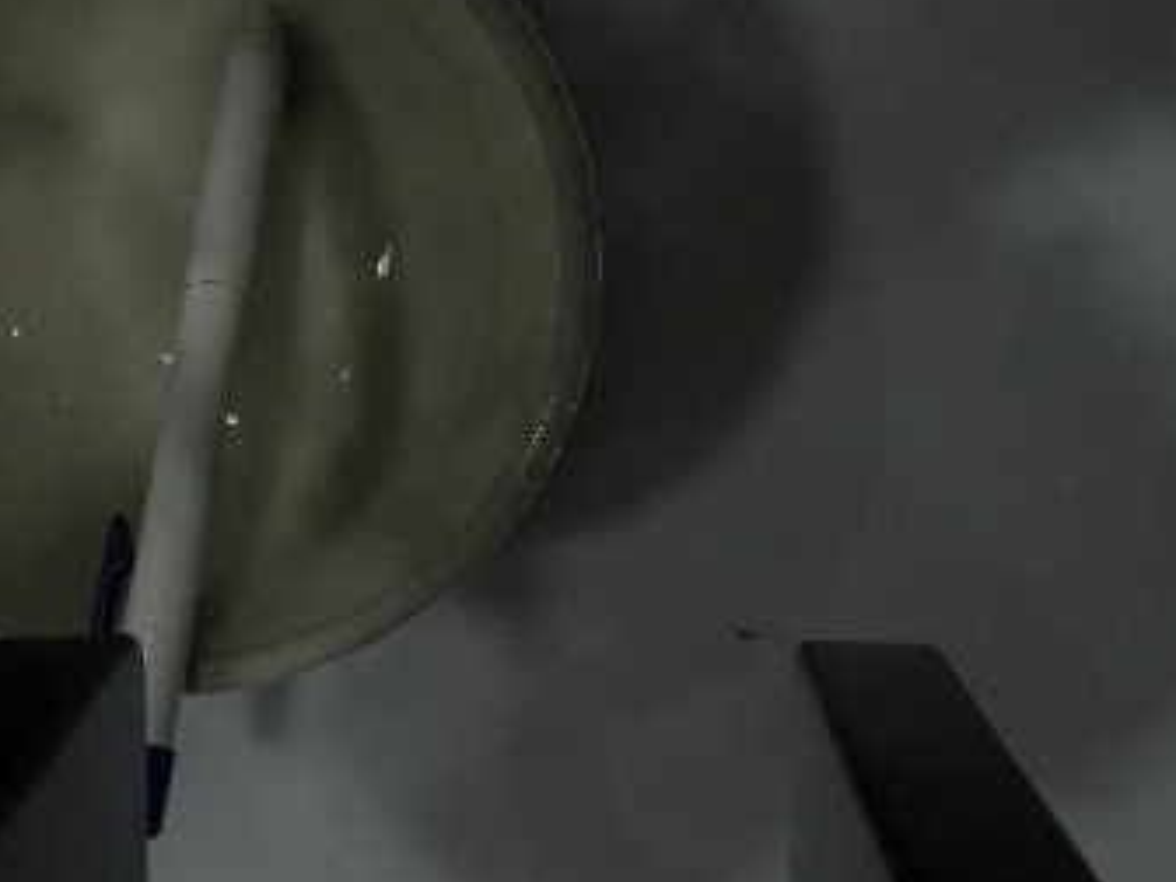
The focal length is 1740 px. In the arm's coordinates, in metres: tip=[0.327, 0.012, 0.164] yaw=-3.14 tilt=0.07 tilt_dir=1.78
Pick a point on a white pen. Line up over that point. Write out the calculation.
White pen: at (260, 57)
Spot straight below the gripper: (506, 215)
Offset right in the picture ≈ -0.041 m
Offset up in the picture ≈ 0.026 m
Picture right, in the arm's axes = (cos(yaw), sin(yaw)) = (cos(-3.14), sin(-3.14)) = (-1.000, -0.002)
Picture up, in the arm's axes = (-sin(yaw), cos(yaw)) = (0.002, -1.000)
Move = offset right * picture right + offset up * picture up = -0.041 * (-1.000, -0.002) + 0.026 * (0.002, -1.000) = (0.041, -0.026) m
New position = tip + move = (0.327, 0.012) + (0.041, -0.026) = (0.368, -0.014) m
Length of the move = sqrt(0.041^2 + (-0.026)^2) = 0.049 m
Lined up to begin with (within 0.02 m)? 0.049 >= 0.02, so no
